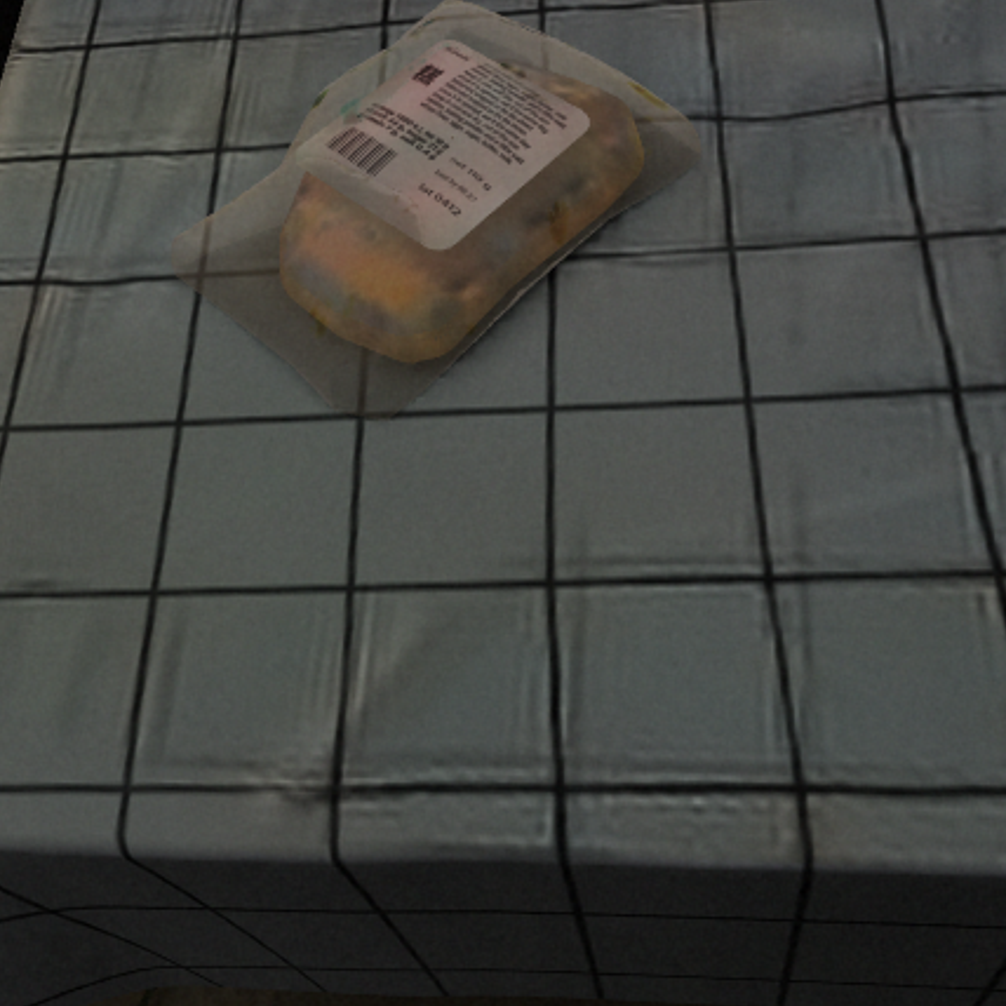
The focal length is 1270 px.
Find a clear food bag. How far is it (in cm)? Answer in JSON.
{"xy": [471, 116], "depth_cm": 38.4}
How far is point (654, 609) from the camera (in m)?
0.337
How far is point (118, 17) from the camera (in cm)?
47.5
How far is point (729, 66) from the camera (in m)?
0.423
